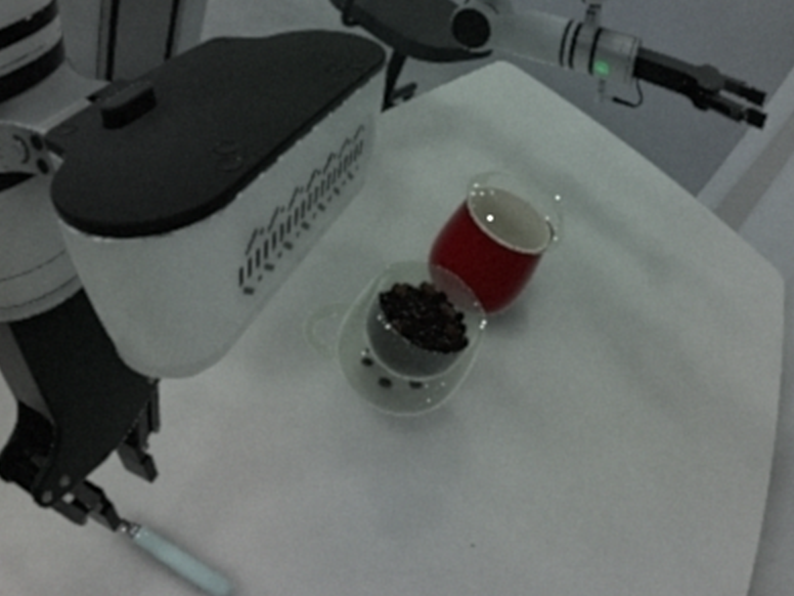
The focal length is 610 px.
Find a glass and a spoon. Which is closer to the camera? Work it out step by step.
Glass: at (377, 347), depth ≈ 38.8 cm
Spoon: at (170, 556), depth ≈ 31.0 cm
Depths: 31.0 < 38.8
Answer: spoon
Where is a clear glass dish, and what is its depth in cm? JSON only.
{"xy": [488, 197], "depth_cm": 46.0}
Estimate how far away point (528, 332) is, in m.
0.532
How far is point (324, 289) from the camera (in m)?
0.492
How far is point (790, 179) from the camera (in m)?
1.116
